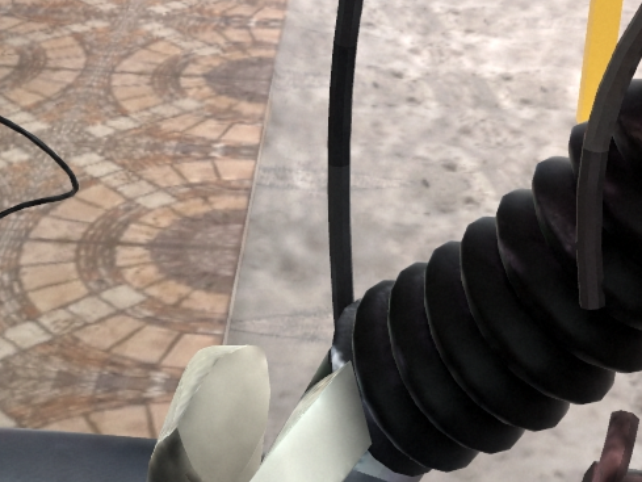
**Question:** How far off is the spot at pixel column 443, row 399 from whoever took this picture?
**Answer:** approx. 304 millimetres

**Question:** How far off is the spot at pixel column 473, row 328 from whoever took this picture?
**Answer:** approx. 299 millimetres

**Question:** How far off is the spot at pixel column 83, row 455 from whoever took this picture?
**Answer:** approx. 237 millimetres

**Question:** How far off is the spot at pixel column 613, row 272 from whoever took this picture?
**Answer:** approx. 273 millimetres

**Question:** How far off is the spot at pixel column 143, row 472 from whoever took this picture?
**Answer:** approx. 232 millimetres

